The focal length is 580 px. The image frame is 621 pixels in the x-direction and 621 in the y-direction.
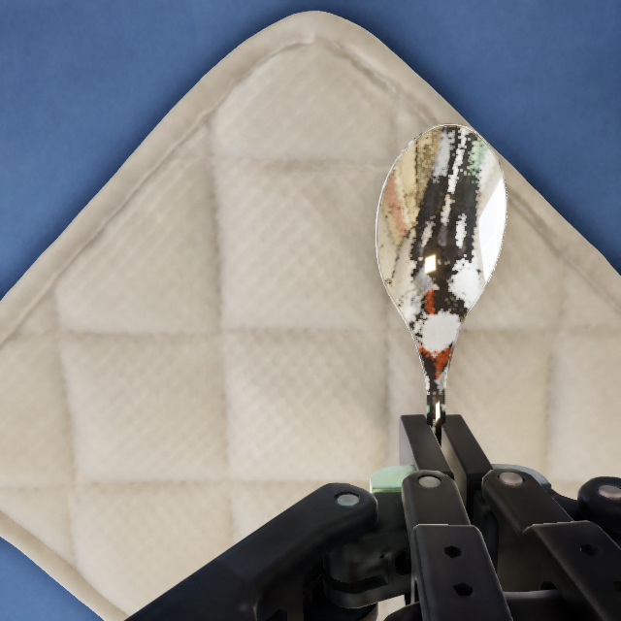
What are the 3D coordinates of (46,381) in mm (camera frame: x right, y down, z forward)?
(-86, 23, 189)

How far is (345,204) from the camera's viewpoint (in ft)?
0.572

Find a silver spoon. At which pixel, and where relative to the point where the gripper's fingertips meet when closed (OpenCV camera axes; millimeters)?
(450,260), offset (3, -53, -12)

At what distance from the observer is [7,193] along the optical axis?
0.188 metres

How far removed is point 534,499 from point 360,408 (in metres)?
0.079

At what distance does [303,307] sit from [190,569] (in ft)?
0.332

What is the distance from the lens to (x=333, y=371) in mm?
185

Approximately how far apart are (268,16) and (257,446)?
13.5cm

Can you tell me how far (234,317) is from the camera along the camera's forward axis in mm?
185

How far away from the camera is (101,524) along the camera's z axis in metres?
0.199

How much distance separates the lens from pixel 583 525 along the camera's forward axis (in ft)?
0.324

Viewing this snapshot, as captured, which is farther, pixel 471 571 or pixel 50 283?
pixel 50 283

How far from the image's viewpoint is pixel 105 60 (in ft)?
0.588

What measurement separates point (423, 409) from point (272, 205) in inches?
3.20

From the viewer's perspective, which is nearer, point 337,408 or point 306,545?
point 306,545

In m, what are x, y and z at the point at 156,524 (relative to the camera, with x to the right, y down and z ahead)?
(-0.053, 0.073, 0.198)

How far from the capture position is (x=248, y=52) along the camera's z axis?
0.558ft

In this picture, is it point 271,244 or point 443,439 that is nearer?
point 443,439
